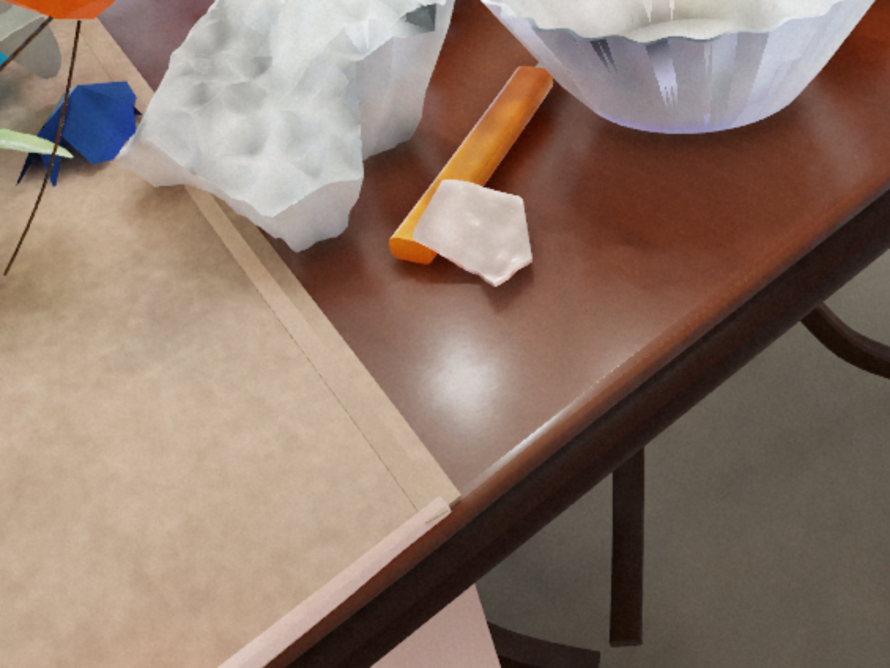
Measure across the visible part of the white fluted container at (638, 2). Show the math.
True size ≈ 12.6 cm
Endpoints: (482, 2), (872, 2)
Apparent size = 872 - 482 = 390 px
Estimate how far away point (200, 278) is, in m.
0.34
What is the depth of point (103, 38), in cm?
49.8
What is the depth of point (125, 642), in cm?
23.2
